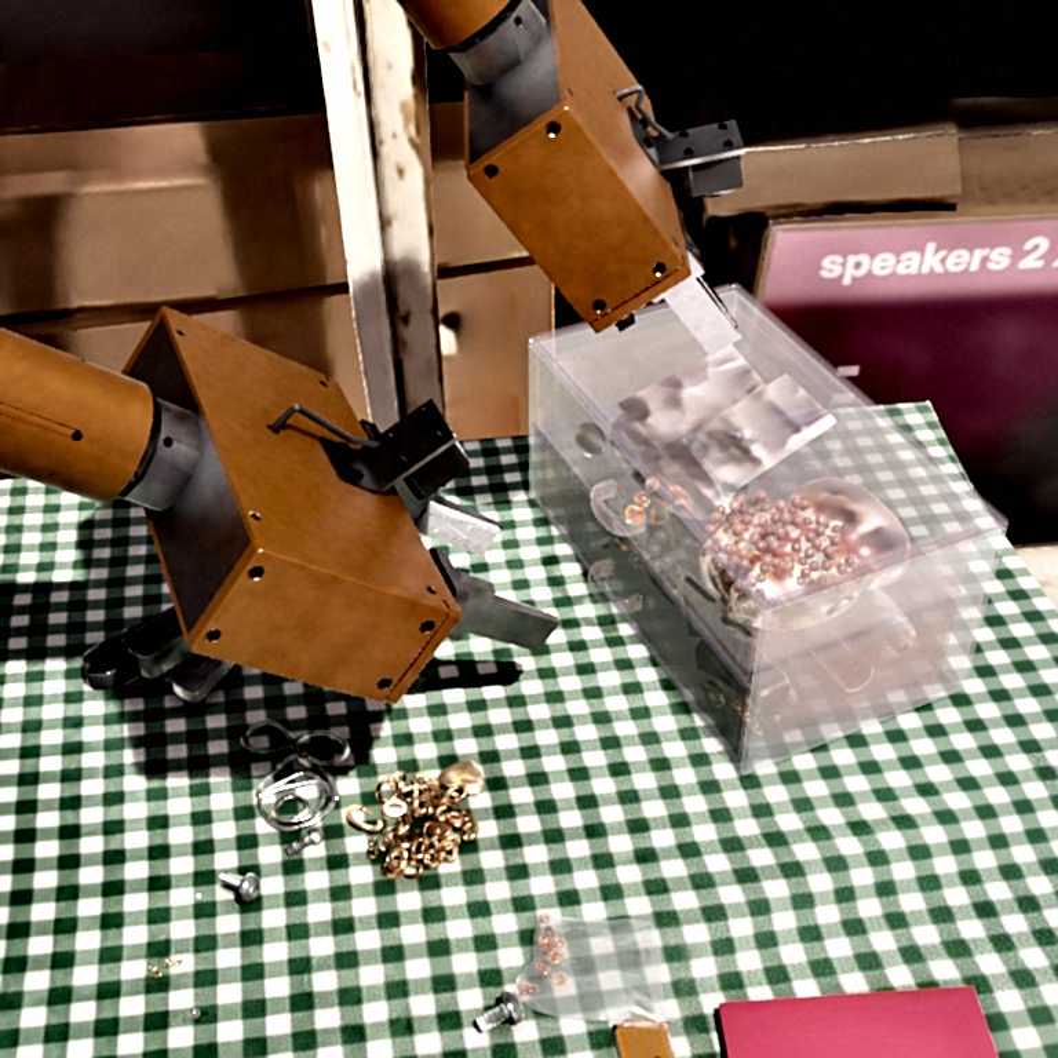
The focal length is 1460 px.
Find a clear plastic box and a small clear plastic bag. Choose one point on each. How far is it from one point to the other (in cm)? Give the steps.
Clear plastic box: at (656, 449), depth ≈ 59.8 cm
Small clear plastic bag: at (599, 970), depth ≈ 51.2 cm
Difference across the image ≈ 18.9 cm
Depth difference = 59.8 - 51.2 = 8.6 cm
Straight-line distance = √(difference across the image² + depth difference²) = √(18.9² + 8.6²) = 20.8 cm
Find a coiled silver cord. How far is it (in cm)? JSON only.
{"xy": [278, 784], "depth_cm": 58.1}
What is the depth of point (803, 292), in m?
1.12
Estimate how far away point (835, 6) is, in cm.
136.4
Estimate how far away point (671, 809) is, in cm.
57.3
